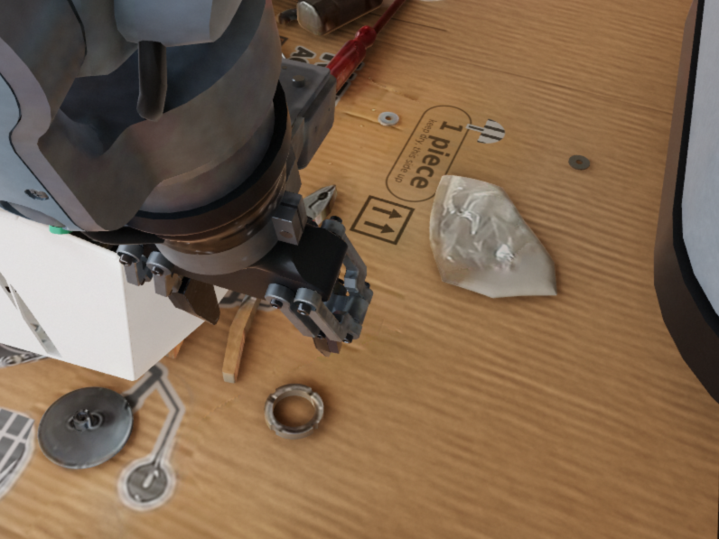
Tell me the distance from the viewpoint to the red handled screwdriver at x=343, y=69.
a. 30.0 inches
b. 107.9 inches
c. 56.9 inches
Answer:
a
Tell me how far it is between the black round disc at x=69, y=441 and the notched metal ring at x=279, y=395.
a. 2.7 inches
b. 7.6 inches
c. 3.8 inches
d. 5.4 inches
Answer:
d
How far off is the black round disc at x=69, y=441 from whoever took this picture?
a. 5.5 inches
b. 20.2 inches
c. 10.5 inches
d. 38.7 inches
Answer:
b
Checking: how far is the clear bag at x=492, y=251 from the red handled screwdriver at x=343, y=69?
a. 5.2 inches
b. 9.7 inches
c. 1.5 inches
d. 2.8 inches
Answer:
b
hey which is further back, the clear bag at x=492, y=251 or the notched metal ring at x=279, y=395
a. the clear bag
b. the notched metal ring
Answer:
a
